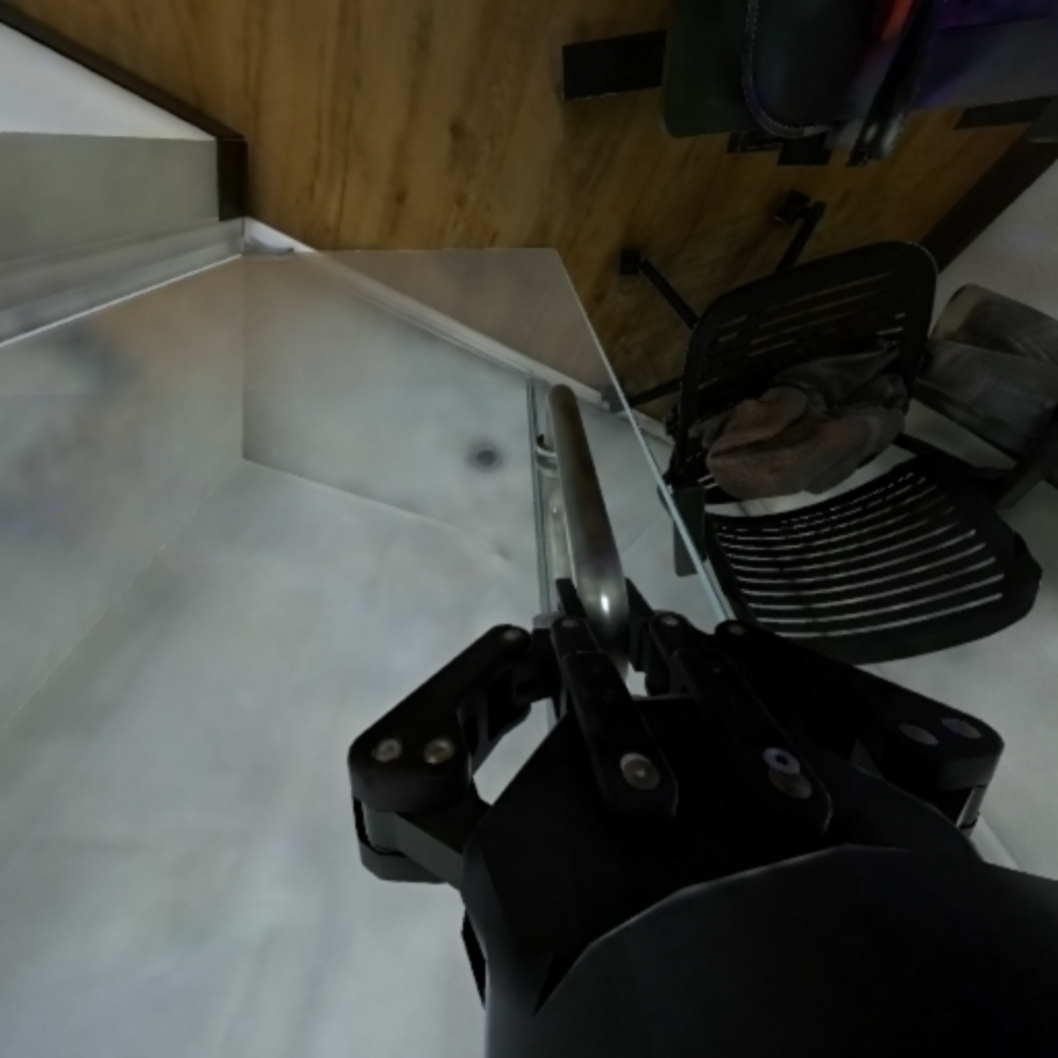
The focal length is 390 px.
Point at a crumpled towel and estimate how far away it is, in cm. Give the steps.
Location: (846, 372)
Edge pixels: (835, 353), (839, 419)
Span in pixels = √((839 − 835)² + (419 − 353)²) = 66 px
True span ≈ 12.0 cm
Depth = focal length × true span / span in pixels = 390 × 12.0 / 66 = 70.9 cm
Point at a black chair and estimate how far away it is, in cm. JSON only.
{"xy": [749, 381], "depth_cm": 77.9}
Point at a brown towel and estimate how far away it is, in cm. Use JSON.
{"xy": [759, 443], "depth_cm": 74.0}
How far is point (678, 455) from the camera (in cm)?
84.9
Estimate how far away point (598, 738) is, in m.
0.073
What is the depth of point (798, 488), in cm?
74.7
